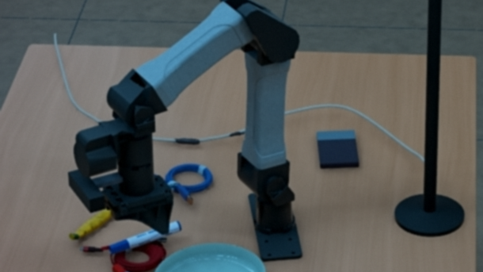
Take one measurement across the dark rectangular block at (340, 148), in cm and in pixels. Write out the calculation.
Actual size ≈ 7.1 cm
Edge pixels: (318, 150), (357, 148)
Size in pixels = √((357 - 318)² + (150 - 148)²) = 39 px
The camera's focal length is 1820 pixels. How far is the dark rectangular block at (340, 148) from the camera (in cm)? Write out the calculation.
Distance = focal length · actual size / size in pixels = 1820 · 7.1 / 39 = 331.3 cm
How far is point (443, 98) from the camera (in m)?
3.462
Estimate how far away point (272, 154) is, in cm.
298.7
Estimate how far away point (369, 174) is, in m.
3.237
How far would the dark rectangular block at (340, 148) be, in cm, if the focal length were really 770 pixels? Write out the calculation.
Distance = focal length · actual size / size in pixels = 770 · 7.1 / 39 = 140.2 cm
